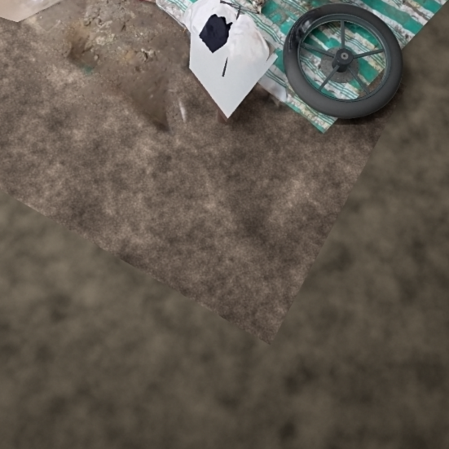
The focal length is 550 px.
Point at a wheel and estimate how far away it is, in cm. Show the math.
Pixel: (333, 60)
Opposite edges: (282, 60), (403, 60)
Apparent size = 403 - 282 = 121 px
True size ≈ 53.7 cm
Depth = focal length × true size / apparent size = 550 × 53.7 / 121 = 244.1 cm
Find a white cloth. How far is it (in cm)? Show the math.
Pixel: (246, 38)
Opposite edges: (191, 4), (253, 86)
Apparent size = √((253 - 191)² + (86 - 4)²) = 103 px
True size ≈ 44.4 cm
Depth = focal length × true size / apparent size = 550 × 44.4 / 103 = 237.1 cm
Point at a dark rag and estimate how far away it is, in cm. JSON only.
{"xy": [211, 29], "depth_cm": 228.5}
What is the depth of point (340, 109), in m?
2.365
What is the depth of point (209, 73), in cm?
225.0
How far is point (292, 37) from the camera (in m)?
2.423
